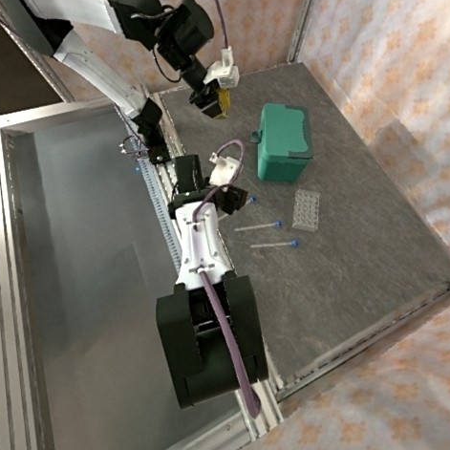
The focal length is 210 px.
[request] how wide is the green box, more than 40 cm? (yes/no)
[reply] no
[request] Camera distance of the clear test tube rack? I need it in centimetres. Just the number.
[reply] 71.9
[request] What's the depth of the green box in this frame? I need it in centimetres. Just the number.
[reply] 62.7
